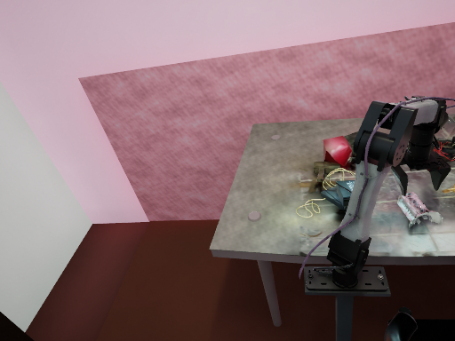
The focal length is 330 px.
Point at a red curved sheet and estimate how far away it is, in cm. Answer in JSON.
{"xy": [343, 155], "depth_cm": 119.5}
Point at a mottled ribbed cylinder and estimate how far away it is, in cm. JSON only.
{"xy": [407, 201], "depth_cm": 101.1}
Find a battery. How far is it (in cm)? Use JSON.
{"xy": [332, 194], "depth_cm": 112.5}
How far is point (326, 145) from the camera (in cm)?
119.1
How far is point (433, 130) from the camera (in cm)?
86.0
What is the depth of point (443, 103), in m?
0.82
